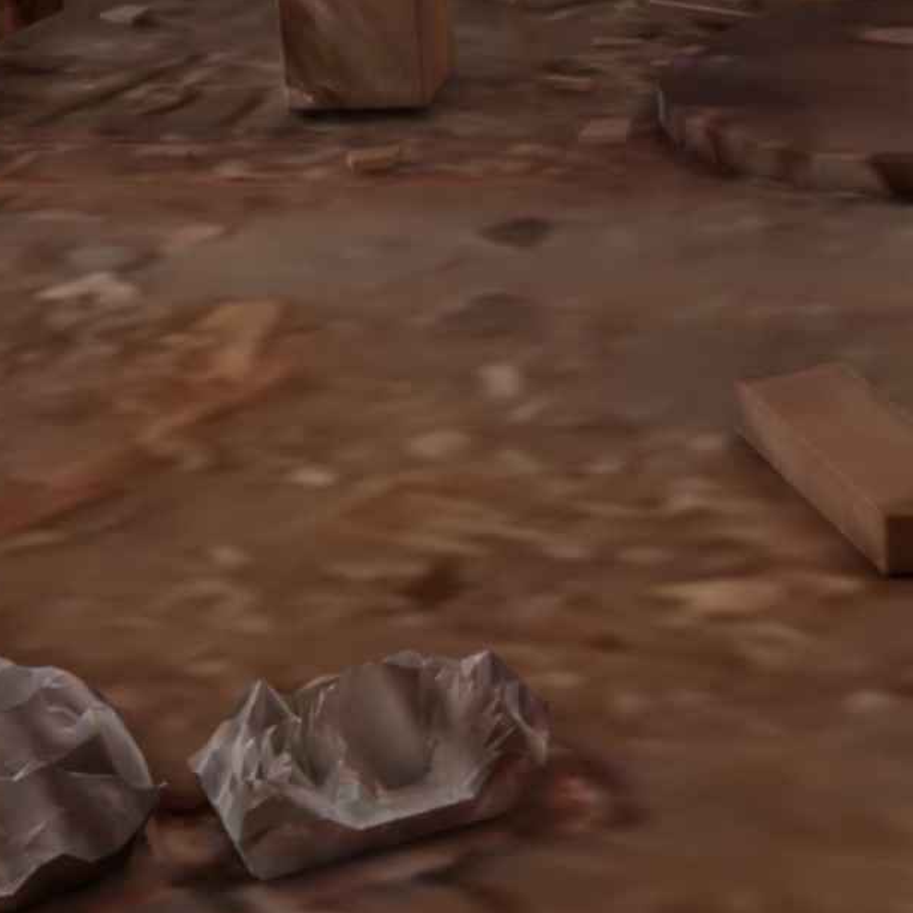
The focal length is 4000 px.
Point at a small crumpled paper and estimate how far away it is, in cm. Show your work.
Location: (345, 756)
Endpoints: (349, 667), (398, 842)
Span in pixels = sqrt((398 - 349)**2 + (842 - 667)**2) = 182 px
True span ~ 1.7 cm
Depth = focal length * true span / span in pixels = 4000 * 1.7 / 182 = 37.4 cm
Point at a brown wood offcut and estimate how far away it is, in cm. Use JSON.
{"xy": [859, 449], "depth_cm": 45.4}
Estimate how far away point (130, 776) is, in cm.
38.7
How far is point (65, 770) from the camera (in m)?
0.382
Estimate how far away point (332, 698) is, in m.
0.386
